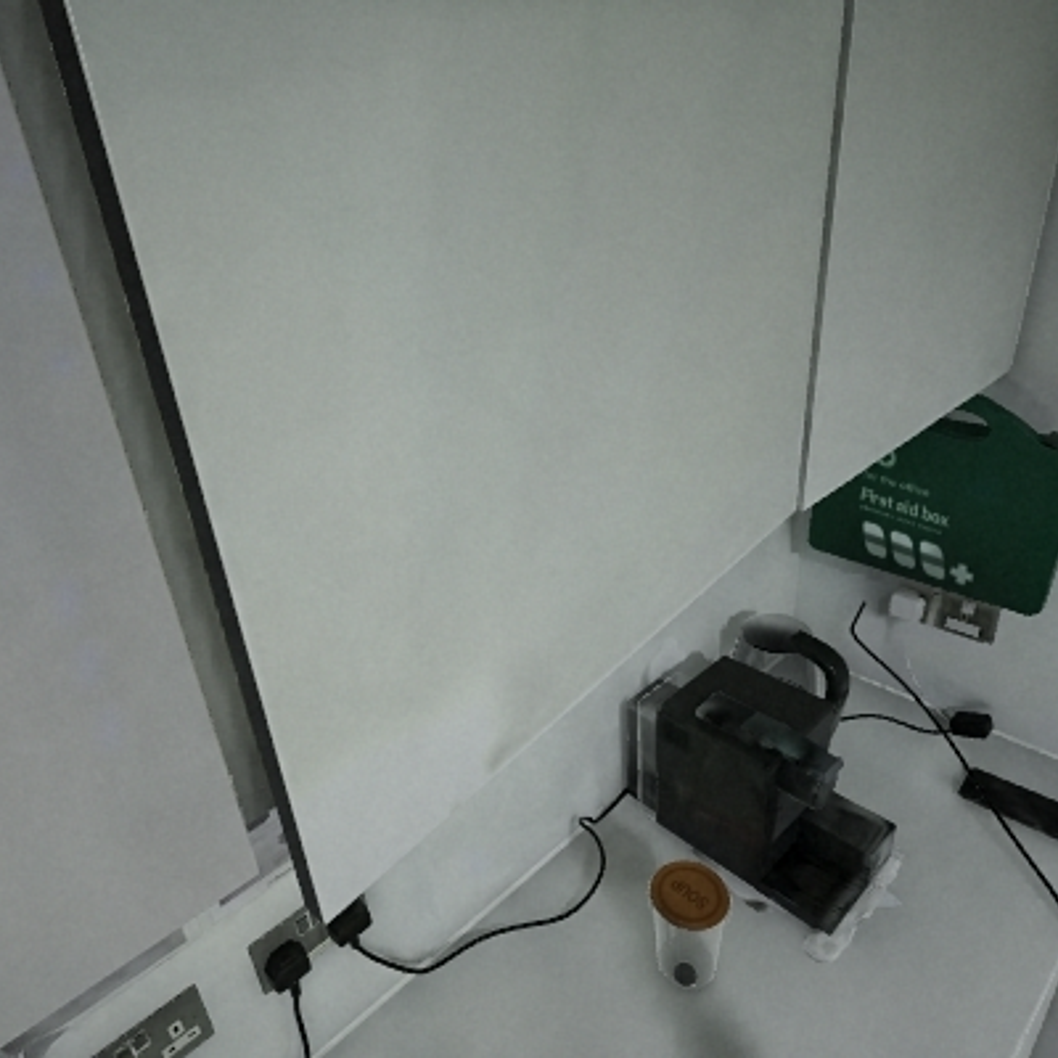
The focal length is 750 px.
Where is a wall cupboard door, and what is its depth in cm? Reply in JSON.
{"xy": [942, 128], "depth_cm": 72.9}
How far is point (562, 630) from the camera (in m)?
0.49
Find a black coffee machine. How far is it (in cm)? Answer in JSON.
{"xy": [731, 805], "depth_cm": 106.5}
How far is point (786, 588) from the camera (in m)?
1.50
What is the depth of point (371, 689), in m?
0.37
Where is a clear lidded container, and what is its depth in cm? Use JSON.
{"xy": [681, 953], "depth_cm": 94.1}
